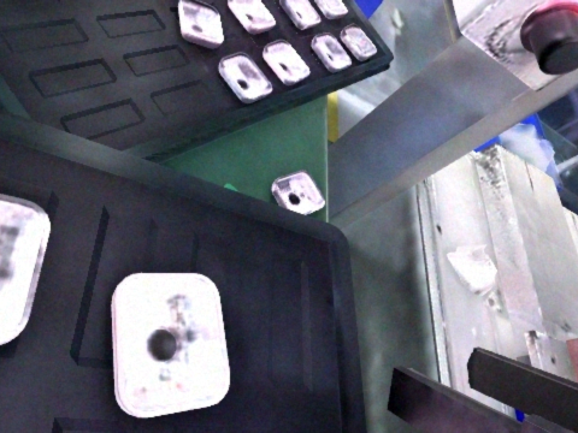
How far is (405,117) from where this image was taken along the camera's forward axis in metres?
0.459

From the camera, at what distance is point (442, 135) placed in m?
0.403

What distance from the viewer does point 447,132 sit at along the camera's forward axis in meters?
0.399

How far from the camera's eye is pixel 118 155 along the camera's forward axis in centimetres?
16.3

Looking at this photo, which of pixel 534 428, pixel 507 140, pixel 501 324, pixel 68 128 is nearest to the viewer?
pixel 534 428

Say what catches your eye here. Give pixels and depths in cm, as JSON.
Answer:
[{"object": "white component", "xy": [152, 312], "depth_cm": 14.7}, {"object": "white tissue scrap", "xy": [466, 261], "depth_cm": 42.6}]

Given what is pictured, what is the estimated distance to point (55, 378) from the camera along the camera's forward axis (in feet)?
0.409

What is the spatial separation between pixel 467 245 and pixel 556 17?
0.755 feet

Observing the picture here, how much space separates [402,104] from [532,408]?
358 millimetres

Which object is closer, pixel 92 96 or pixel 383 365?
pixel 92 96

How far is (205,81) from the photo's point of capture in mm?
349

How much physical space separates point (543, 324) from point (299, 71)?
0.327 metres

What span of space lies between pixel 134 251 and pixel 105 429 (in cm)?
5.7

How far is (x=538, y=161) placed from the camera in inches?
71.50

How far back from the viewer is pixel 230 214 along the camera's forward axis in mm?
186

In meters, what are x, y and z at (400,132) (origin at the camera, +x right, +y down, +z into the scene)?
(0.113, -0.085, 0.456)

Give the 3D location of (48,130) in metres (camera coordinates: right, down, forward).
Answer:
(-0.083, -0.030, 0.151)

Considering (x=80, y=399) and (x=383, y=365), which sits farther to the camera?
(x=383, y=365)
